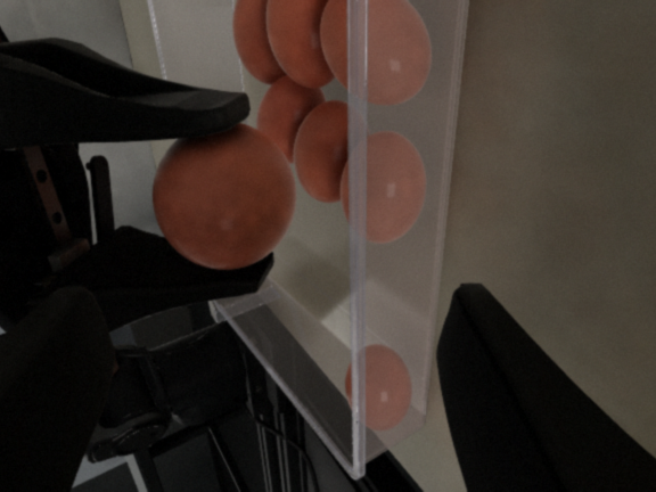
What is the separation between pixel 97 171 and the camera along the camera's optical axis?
17.6 cm

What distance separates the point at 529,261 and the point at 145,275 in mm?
154

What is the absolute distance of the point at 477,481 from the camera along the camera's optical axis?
0.244 feet

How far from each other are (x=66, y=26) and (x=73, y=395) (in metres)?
0.764

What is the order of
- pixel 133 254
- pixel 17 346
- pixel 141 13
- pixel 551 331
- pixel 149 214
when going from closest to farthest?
pixel 17 346
pixel 133 254
pixel 551 331
pixel 141 13
pixel 149 214

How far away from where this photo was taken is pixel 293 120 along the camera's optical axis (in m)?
0.258

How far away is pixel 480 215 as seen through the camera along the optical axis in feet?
0.707

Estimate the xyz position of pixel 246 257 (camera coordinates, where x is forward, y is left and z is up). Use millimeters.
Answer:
(124, 22, -3)

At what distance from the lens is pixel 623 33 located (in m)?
0.145

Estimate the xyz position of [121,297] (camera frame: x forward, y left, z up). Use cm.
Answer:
(14.2, 6.5, -1.6)

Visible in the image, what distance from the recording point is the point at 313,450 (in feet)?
1.848

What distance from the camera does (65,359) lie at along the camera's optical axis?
73 millimetres

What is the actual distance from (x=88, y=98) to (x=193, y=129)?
0.090ft

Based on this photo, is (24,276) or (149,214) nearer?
(24,276)

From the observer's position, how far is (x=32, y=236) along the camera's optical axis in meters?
0.161

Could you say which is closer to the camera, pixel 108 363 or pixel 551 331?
pixel 108 363

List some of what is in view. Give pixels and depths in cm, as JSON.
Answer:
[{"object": "brown egg", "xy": [214, 205], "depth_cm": 11.3}]

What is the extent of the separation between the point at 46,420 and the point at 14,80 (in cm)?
8.9
